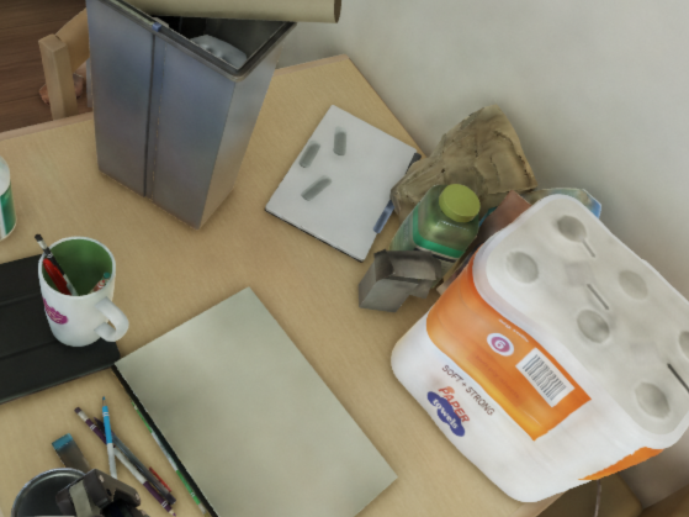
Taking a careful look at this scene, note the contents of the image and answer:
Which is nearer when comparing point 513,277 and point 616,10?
point 513,277

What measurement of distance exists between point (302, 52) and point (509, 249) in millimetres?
879

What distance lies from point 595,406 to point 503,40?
0.594m

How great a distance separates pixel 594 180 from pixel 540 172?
0.327 feet

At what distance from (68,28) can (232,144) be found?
1.226ft

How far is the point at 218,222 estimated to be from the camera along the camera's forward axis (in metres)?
1.074

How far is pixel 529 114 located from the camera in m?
1.074

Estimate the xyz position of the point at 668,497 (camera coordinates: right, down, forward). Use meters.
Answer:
(0.519, 0.382, 1.086)

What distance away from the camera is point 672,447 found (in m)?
1.078

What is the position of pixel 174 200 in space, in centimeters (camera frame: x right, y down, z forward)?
(-25.8, -8.8, 101.2)

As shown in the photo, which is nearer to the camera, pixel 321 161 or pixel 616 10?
pixel 616 10

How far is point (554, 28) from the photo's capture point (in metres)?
0.984

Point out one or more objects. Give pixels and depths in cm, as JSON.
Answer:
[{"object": "flat white square slab", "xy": [345, 173], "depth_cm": 119.8}, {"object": "flat rectangular slab", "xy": [279, 438], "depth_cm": 89.9}, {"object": "purple white pencil", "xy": [121, 458], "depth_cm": 83.7}, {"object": "orange white paper towel pack", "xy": [557, 359], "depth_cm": 78.3}]

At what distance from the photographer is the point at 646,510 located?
3.701ft

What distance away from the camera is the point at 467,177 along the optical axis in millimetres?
1089

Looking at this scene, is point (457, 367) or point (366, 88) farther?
point (366, 88)

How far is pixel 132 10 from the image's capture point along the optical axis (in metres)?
0.758

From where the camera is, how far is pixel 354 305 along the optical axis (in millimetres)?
1070
